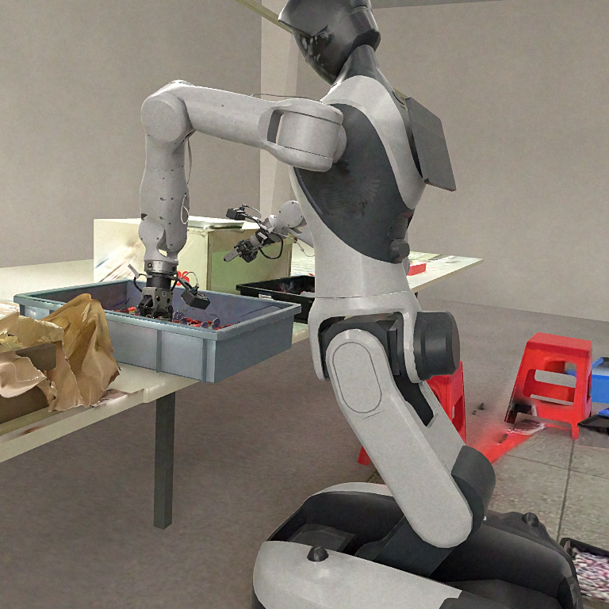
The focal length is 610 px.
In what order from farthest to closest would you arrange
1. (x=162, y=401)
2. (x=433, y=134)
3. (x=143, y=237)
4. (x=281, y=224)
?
1. (x=162, y=401)
2. (x=281, y=224)
3. (x=143, y=237)
4. (x=433, y=134)

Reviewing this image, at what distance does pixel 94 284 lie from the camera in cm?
173.0

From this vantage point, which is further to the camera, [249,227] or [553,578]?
[249,227]

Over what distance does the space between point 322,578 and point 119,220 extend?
4.583ft

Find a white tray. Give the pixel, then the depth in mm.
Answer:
[202, 221], 1911 mm

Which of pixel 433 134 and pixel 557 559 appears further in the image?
pixel 557 559

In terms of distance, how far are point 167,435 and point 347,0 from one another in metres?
1.40

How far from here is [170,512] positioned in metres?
2.08

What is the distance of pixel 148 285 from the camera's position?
1404 mm

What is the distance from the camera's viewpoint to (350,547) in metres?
1.65

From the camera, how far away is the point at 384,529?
1.62 metres

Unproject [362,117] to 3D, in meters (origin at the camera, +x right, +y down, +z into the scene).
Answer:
(0.117, -0.374, 1.212)

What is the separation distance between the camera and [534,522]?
4.921 feet

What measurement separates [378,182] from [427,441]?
21.84 inches

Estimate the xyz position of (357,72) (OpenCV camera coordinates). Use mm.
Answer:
(113, -495, 1293)

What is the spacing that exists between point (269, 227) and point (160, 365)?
58.4cm

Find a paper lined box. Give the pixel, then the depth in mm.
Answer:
[45,379], 964 mm

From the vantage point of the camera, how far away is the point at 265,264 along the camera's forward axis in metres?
2.49

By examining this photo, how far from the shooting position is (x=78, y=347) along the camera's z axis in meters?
1.21
